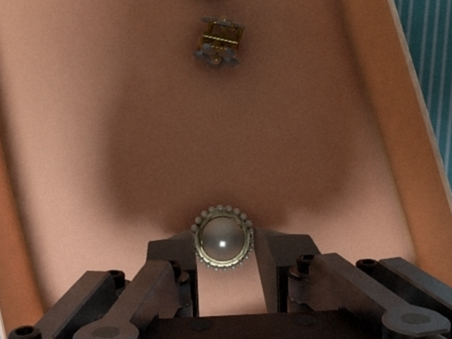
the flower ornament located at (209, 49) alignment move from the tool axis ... 0.1 in left and 2.3 in up
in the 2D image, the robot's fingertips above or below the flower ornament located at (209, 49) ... below
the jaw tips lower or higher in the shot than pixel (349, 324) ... higher
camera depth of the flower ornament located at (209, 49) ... 9.4 in
